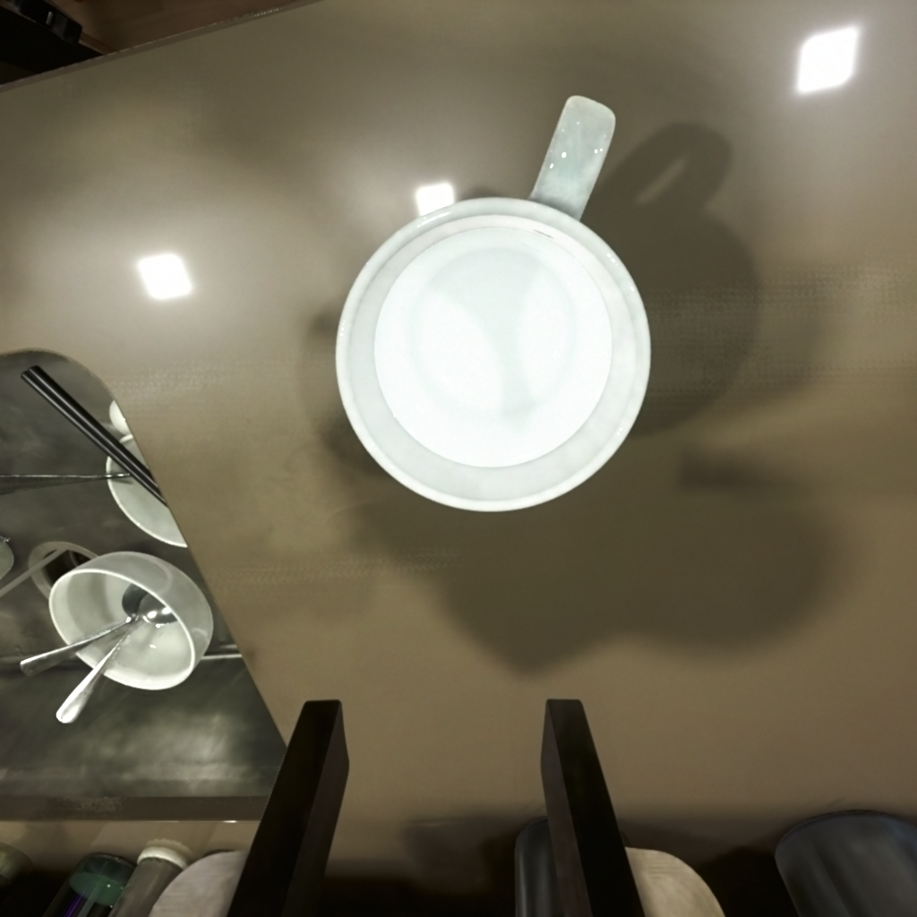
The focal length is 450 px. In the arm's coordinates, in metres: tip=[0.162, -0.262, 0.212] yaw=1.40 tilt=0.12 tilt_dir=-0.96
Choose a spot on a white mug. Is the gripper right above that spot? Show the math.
White mug: at (515, 400)
Spot straight below the gripper: (476, 460)
Offset right in the image ≈ 0.015 m
Offset up in the image ≈ 0.046 m
Image right, in the arm's axes = (cos(yaw), sin(yaw)) = (cos(1.40), sin(1.40)) = (0.170, 0.985)
Image up, in the arm's axes = (-sin(yaw), cos(yaw)) = (-0.985, 0.170)
Move = offset right × image right + offset up × image up = 0.015 × (0.170, 0.985) + 0.046 × (-0.985, 0.170) = (-0.043, 0.023) m
New position = tip + move = (0.162, -0.262) + (-0.043, 0.023) = (0.119, -0.239) m
Length of the move = √((-0.043)² + 0.023²) = 0.049 m
Lined up (within 0.02 m)? 0.049 ≥ 0.02, so no
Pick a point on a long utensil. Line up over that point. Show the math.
Long utensil: at (20, 486)
Spot straight below the gripper: (476, 460)
Offset right in the image ≈ -0.349 m
Offset up in the image ≈ -0.070 m
Image right, in the arm's axes = (cos(yaw), sin(yaw)) = (cos(1.40), sin(1.40)) = (0.170, 0.985)
Image up, in the arm's axes = (-sin(yaw), cos(yaw)) = (-0.985, 0.170)
Move = offset right × image right + offset up × image up = -0.349 × (0.170, 0.985) + (-0.070) × (-0.985, 0.170) = (0.010, -0.356) m
New position = tip + move = (0.162, -0.262) + (0.010, -0.356) = (0.172, -0.618) m
Length of the move = √(0.010² + (-0.356)²) = 0.356 m
Lined up before the move (within 0.02 m)? 0.356 ≥ 0.02, so no
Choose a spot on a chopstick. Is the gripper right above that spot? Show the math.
Chopstick: at (72, 418)
Spot straight below the gripper: (476, 460)
Offset right in the image ≈ -0.316 m
Offset up in the image ≈ -0.024 m, ignoring height (the point only appears above the landing spot because of the viewpoint)
Image right, in the arm's axes = (cos(yaw), sin(yaw)) = (cos(1.40), sin(1.40)) = (0.170, 0.985)
Image up, in the arm's axes = (-sin(yaw), cos(yaw)) = (-0.985, 0.170)
Move = offset right × image right + offset up × image up = -0.316 × (0.170, 0.985) + (-0.024) × (-0.985, 0.170) = (-0.030, -0.315) m
New position = tip + move = (0.162, -0.262) + (-0.030, -0.315) = (0.132, -0.577) m
Length of the move = √((-0.030)² + (-0.315)²) = 0.316 m
Lined up (within 0.02 m)? 0.316 ≥ 0.02, so no
